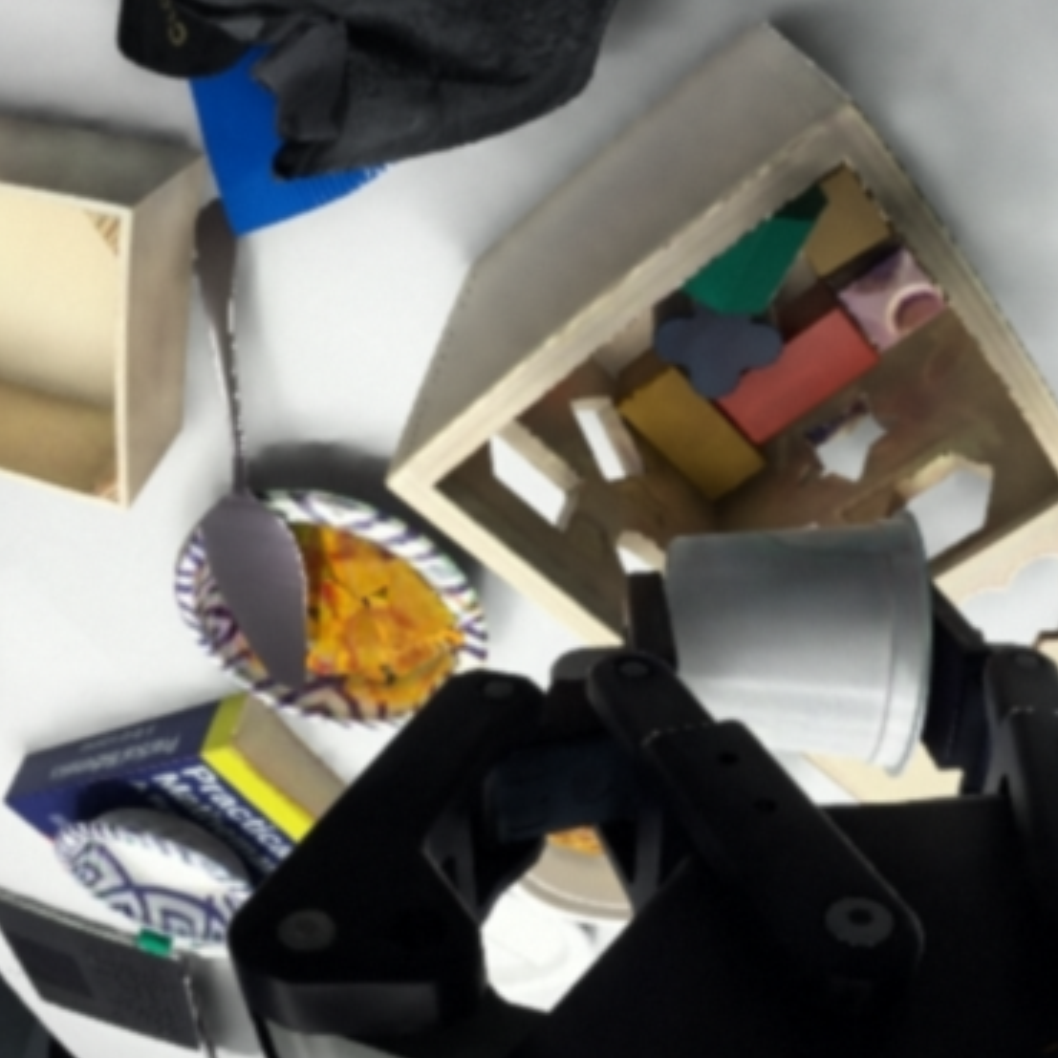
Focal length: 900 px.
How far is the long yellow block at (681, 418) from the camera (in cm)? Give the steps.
Actual size ≈ 6.3 cm
Edges: (627, 364), (745, 481)
Size in pixels = √((745 - 627)² + (481 - 364)²) = 166 px
Distance = focal length × actual size / size in pixels = 900 × 6.3 / 166 = 34.2 cm
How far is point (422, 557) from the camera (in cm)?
36.9
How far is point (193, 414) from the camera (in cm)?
36.7
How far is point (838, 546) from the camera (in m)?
0.153
